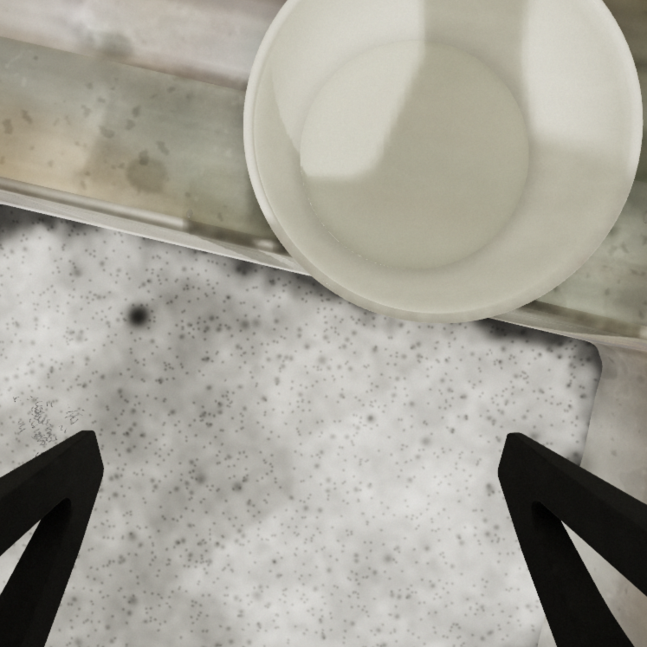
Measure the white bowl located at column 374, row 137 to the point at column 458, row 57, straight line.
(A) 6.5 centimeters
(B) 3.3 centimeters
(B)
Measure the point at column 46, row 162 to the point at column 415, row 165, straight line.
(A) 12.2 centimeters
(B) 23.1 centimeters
(A)
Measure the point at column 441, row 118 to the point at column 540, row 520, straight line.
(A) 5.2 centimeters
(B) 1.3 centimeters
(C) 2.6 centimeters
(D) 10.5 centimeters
(D)
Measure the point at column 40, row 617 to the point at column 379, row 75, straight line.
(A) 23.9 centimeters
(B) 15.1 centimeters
(B)
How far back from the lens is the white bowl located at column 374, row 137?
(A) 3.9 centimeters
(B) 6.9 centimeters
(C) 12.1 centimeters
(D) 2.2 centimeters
(C)
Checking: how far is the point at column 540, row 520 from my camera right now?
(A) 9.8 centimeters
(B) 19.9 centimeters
(A)
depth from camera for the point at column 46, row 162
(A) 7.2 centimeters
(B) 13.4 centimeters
(B)
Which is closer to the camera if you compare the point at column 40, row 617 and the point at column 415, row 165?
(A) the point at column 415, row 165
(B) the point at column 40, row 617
(B)
